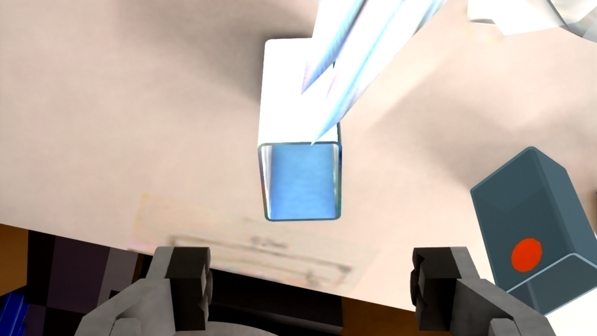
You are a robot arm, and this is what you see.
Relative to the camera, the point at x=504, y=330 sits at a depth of 14.4 centimetres.
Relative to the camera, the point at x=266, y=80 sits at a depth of 24.9 centimetres.
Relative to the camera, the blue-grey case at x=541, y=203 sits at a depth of 28.9 centimetres.
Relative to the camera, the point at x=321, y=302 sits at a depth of 43.9 centimetres.
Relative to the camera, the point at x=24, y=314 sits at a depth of 152.0 centimetres.
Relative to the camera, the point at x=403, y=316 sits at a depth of 72.0 centimetres.
